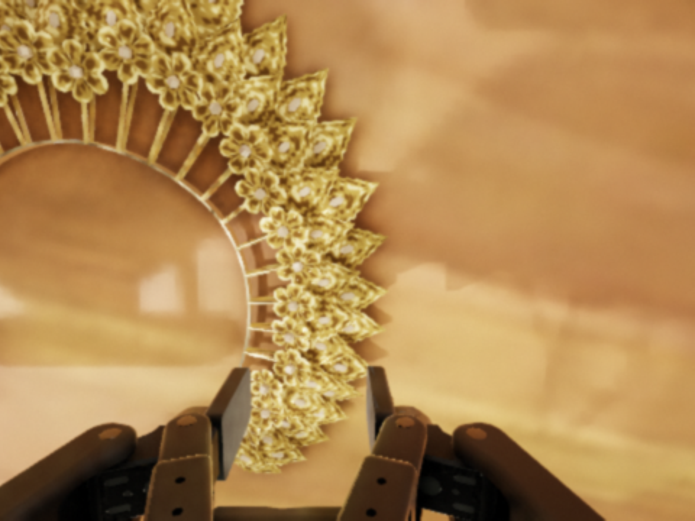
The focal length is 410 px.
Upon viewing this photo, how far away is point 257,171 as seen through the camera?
0.635ft

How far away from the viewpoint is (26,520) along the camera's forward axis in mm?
82

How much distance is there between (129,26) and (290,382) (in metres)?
0.188

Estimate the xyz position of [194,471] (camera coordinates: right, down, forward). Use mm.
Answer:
(-33, 45, 87)

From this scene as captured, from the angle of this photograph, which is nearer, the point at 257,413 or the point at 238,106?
the point at 238,106

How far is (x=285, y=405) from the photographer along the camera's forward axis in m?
0.236

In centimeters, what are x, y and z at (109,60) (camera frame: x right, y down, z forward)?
(-10.8, -9.1, 18.2)

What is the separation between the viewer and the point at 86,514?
0.354 feet

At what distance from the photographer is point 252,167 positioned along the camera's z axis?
0.196m

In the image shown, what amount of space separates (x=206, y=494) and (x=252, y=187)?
145 mm

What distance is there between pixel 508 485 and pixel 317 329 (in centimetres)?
14.3

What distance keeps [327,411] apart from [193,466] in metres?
0.163

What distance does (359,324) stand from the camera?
0.231 m

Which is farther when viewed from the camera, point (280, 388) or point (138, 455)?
point (280, 388)

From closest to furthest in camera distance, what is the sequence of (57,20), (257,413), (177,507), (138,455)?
(177,507) < (138,455) < (57,20) < (257,413)

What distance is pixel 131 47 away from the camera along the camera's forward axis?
0.597ft

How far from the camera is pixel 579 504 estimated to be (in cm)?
8.4
